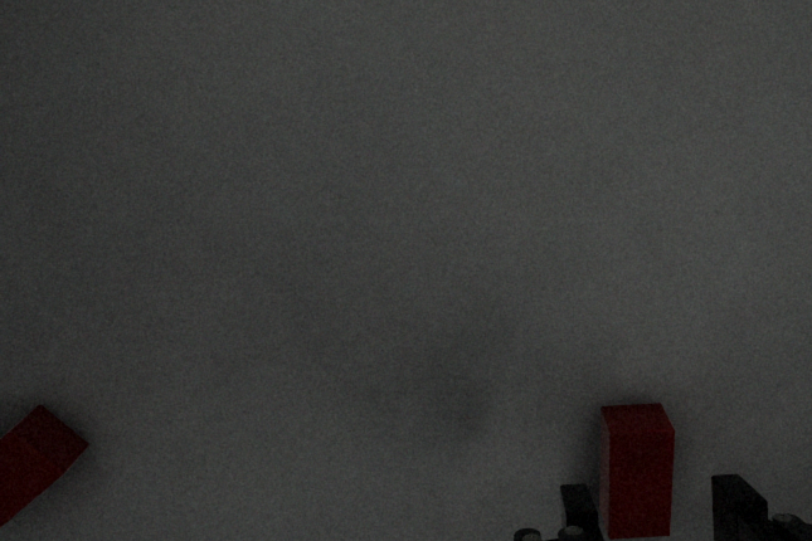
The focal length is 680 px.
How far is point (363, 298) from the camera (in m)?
0.205
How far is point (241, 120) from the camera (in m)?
0.187
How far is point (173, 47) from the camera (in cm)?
18.1
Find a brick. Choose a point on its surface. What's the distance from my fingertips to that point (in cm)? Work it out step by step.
Where the fingertips would meet: pixel (653, 516), depth ≈ 18.3 cm
Brick: pixel (632, 466), depth ≈ 20.7 cm
Ahead = object depth - fingertip depth = 20.7 - 18.3 = 2.4 cm
Right of the fingertips ≈ 0.0 cm
Down from the fingertips ≈ -0.6 cm
Distance = √(ahead² + right² + down²) = √(2.4² + 0.0² + (-0.6)²) = 2.5 cm
